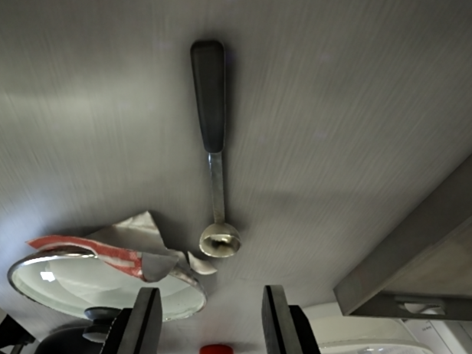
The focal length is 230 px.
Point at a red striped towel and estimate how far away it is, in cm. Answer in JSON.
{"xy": [145, 262], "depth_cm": 22.1}
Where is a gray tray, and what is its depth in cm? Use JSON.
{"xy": [445, 252], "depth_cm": 27.2}
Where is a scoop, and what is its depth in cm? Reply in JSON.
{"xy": [201, 55], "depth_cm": 12.6}
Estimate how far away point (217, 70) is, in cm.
13.1
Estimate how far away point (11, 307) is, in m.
0.379
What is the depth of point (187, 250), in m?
0.275
